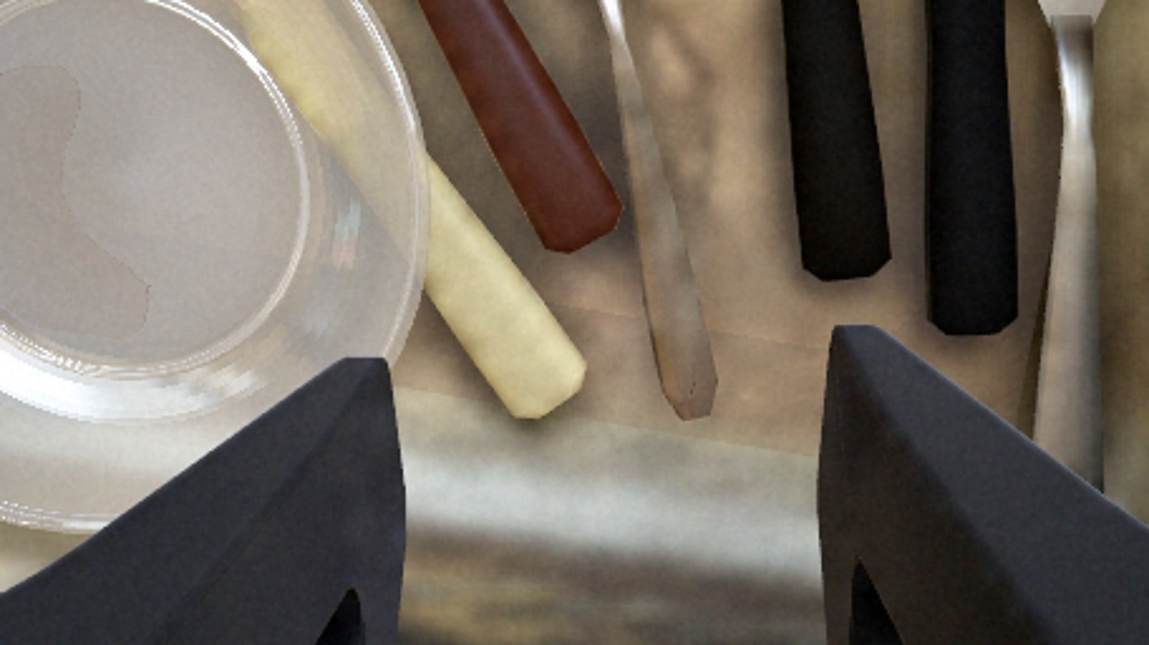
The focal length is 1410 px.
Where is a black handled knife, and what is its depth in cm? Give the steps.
Position in the image: (830, 159)
Endpoints: (786, 92), (869, 83)
Span in the image = sqrt((869 - 786)^2 + (92 - 83)^2) = 83 px
Real span ≈ 1.5 cm
Distance = focal length * real span / span in the image = 1410 * 1.5 / 83 = 25.5 cm
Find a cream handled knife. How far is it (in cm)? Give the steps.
Position in the image: (469, 301)
Endpoints: (443, 315), (514, 264)
Span in the image = sqrt((514 - 443)^2 + (315 - 264)^2) = 87 px
Real span ≈ 1.6 cm
Distance = focal length * real span / span in the image = 1410 * 1.6 / 87 = 25.9 cm
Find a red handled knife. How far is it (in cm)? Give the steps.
Position in the image: (545, 172)
Endpoints: (456, 81), (528, 42)
Span in the image = sqrt((528 - 456)^2 + (81 - 42)^2) = 82 px
Real span ≈ 1.5 cm
Distance = focal length * real span / span in the image = 1410 * 1.5 / 82 = 25.8 cm
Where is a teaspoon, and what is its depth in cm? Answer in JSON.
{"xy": [656, 273], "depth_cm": 27.1}
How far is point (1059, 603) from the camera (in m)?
0.047
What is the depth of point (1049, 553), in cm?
5.1
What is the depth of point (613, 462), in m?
0.276
